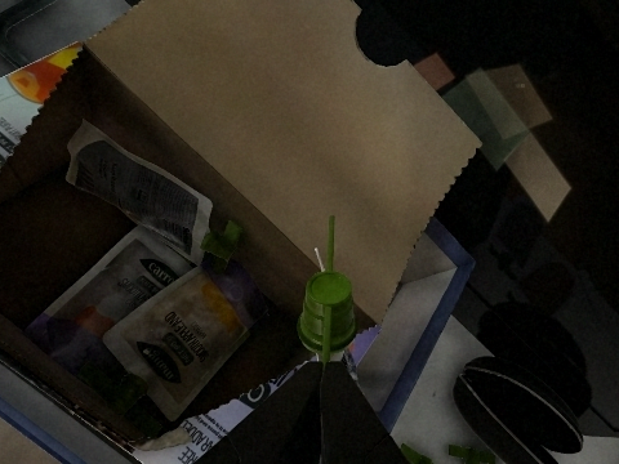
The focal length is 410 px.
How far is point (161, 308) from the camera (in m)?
0.301
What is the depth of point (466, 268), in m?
0.365
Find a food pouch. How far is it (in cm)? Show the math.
Location: (334, 333)
Endpoints: (303, 307), (353, 303)
Size in the image = √((353 − 303)² + (307 − 303)²) = 50 px
Physical size ≈ 1.4 cm
Distance = focal length × physical size ÷ size in the image = 410 × 1.4 ÷ 50 = 11.5 cm
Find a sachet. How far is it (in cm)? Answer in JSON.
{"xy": [154, 190], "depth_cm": 29.2}
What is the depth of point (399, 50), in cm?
28.1
